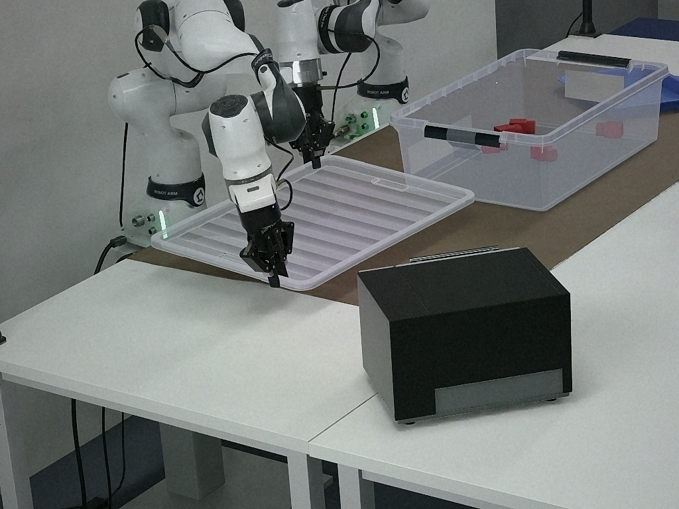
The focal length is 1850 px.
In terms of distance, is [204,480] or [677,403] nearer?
[677,403]

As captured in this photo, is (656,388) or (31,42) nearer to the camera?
(656,388)

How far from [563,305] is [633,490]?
34.5cm

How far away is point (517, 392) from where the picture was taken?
292.4 centimetres

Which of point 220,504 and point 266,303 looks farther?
point 220,504

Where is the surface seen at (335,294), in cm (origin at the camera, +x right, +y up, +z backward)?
(-0.8, -7.5, -343.3)

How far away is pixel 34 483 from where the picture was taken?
4.42 m

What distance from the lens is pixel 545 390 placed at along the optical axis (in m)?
2.94

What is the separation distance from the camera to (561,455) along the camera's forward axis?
2787 mm

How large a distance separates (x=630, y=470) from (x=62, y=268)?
2049mm

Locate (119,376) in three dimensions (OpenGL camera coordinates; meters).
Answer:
(-0.376, -0.208, -3.162)

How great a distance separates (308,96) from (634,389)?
3.785ft

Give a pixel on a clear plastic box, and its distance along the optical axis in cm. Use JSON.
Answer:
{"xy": [608, 96], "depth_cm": 419.5}

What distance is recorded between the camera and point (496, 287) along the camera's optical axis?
2.92 m

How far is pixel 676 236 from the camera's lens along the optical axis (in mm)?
3599

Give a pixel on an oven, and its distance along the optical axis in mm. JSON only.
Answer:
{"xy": [491, 356], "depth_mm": 2889}

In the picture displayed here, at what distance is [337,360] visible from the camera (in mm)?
3162

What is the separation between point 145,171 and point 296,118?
4.597 feet

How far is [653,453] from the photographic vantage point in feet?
9.10
